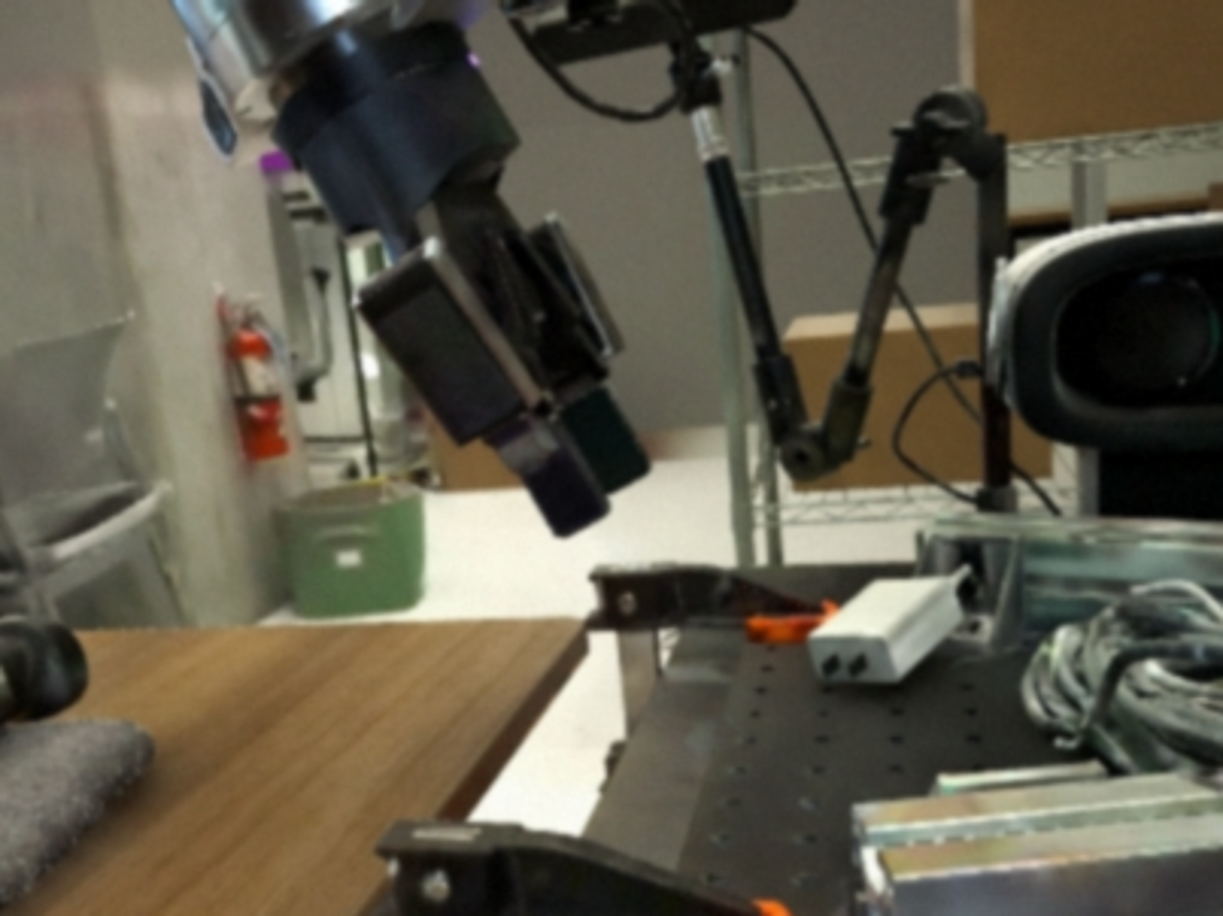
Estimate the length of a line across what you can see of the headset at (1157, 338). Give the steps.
True span ≈ 9.4 cm
Edge pixels: (1153, 218), (1161, 448)
Apparent span = √((1161 − 1153)² + (448 − 218)²) = 230 px
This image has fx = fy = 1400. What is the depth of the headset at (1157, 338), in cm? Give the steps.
Distance = focal length × true span / apparent span = 1400 × 9.4 / 230 = 57.2 cm
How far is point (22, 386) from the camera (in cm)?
219.5
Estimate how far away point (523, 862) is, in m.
0.353
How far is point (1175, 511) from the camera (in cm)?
59.0
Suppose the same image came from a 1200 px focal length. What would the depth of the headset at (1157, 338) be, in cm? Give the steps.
Distance = focal length × true span / apparent span = 1200 × 9.4 / 230 = 49.0 cm
